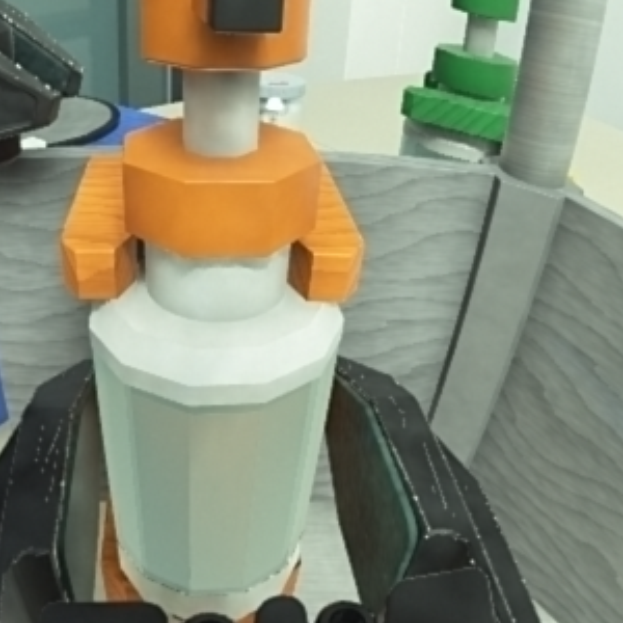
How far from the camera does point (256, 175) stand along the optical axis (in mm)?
81

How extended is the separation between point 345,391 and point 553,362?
66 mm

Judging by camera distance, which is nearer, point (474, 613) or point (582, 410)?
point (474, 613)

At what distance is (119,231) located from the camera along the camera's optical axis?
94 millimetres

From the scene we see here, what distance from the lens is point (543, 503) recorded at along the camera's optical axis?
6.21 inches

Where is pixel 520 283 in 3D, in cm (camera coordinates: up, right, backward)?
(0.7, 4.7, -14.3)

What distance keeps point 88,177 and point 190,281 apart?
0.037 metres

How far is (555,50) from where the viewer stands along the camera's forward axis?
0.390 feet

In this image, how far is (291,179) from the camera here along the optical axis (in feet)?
0.272

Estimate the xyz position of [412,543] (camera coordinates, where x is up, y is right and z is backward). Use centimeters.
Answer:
(-2.8, 1.3, -7.7)

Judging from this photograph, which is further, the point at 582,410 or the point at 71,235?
the point at 582,410

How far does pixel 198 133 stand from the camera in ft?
0.275

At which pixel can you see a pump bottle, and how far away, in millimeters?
[210, 418], 91 millimeters

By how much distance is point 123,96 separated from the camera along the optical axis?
1173 millimetres

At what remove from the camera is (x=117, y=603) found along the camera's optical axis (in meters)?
0.045

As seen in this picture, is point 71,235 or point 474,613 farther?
point 71,235

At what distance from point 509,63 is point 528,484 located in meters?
0.125

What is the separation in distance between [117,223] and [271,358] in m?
0.032
